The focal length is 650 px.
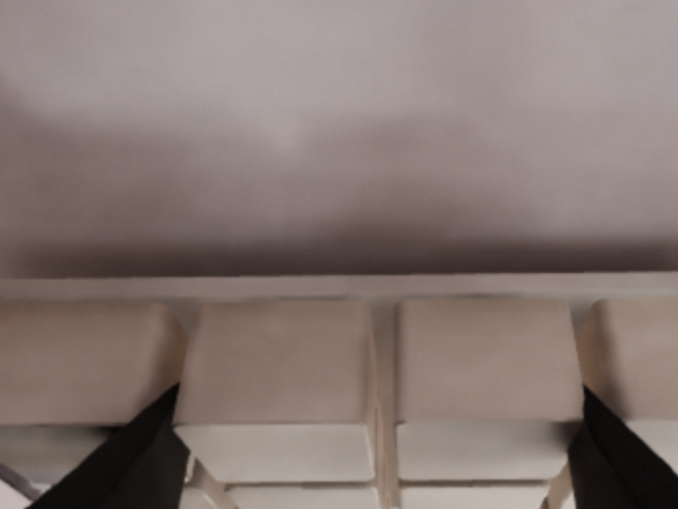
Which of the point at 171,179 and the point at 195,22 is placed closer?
the point at 195,22

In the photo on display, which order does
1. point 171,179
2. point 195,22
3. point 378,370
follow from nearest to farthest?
point 195,22 < point 171,179 < point 378,370

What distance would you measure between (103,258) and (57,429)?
0.107ft

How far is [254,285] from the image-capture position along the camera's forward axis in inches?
4.14

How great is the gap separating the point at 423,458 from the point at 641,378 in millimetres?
36

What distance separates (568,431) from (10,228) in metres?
0.10

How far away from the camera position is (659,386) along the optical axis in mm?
90

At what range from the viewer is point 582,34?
76mm

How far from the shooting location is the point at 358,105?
0.288 ft

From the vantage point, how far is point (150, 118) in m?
0.09

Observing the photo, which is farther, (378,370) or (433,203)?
(378,370)

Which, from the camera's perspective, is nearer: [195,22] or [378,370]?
[195,22]

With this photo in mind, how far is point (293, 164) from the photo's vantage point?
0.10 meters

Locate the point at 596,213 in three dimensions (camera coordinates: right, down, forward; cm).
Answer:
(4.2, -0.7, 10.2)

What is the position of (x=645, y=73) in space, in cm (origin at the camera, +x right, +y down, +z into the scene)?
(3.9, -2.3, 8.0)

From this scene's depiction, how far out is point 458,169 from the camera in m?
0.10

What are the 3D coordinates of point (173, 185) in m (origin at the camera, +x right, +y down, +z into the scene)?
(-0.025, -0.011, 0.103)

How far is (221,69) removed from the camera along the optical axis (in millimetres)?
85

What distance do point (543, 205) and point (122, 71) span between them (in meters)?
0.06

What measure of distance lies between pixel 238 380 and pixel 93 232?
0.04 m

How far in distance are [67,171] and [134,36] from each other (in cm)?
2.9

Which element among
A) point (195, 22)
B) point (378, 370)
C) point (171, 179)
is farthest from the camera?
point (378, 370)

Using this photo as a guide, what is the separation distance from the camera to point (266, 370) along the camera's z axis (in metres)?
0.10
